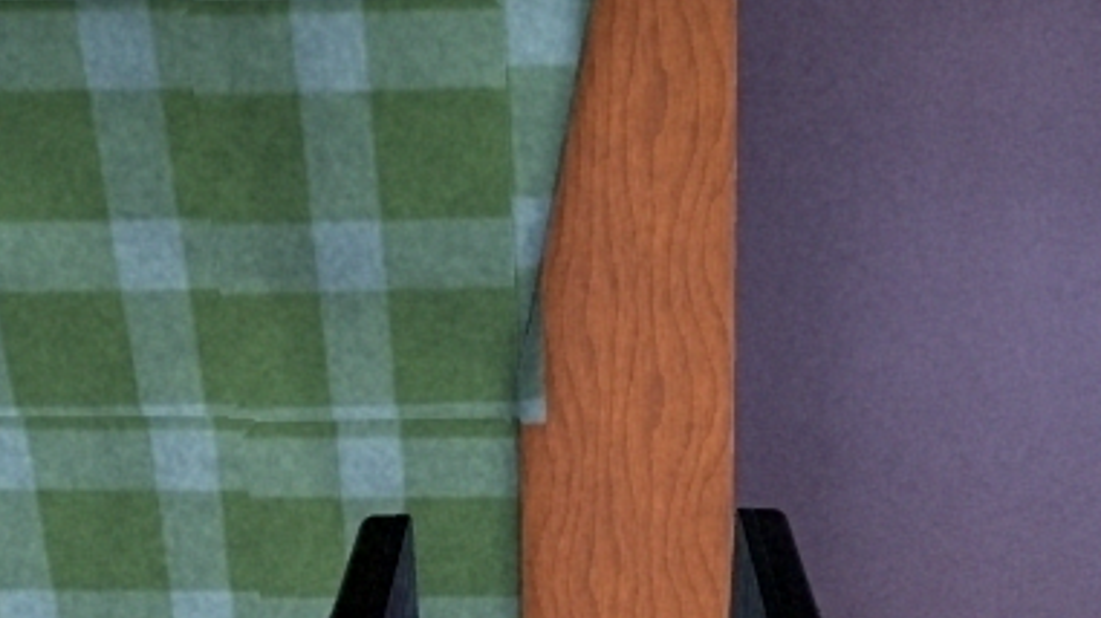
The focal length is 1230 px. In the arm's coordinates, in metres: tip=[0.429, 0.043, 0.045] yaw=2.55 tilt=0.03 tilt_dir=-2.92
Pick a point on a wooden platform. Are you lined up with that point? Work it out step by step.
Wooden platform: at (625, 183)
Spot straight below the gripper: (561, 318)
Offset right in the picture ≈ 0.013 m
Offset up in the picture ≈ 0.028 m
Picture right, in the arm's axes = (cos(yaw), sin(yaw)) = (cos(2.55), sin(2.55)) = (-0.830, 0.558)
Picture up, in the arm's axes = (-sin(yaw), cos(yaw)) = (-0.558, -0.830)
Move = offset right × picture right + offset up × picture up = 0.013 × (-0.830, 0.558) + 0.028 × (-0.558, -0.830) = (-0.026, -0.016) m
Goal = tip + move = (0.429, 0.043) + (-0.026, -0.016) = (0.403, 0.027) m
Length of the move = √((-0.026)² + (-0.016)²) = 0.031 m
Lined up (within 0.02 m)? 0.031 ≥ 0.02, so no
